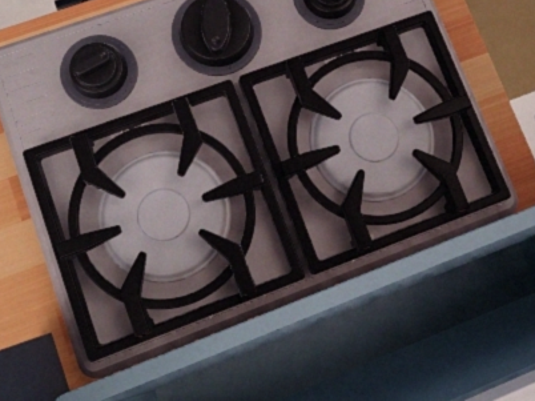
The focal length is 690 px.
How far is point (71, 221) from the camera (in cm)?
40.9
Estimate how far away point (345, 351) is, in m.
0.383
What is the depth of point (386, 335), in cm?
38.6
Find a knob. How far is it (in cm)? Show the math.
Location: (216, 29)
Opposite edges: (190, 4), (242, 57)
Size in pixels = √((242 - 190)² + (57 - 4)²) = 74 px
True size ≈ 4.7 cm
Depth = focal length · true size / size in pixels = 690 · 4.7 / 74 = 43.8 cm
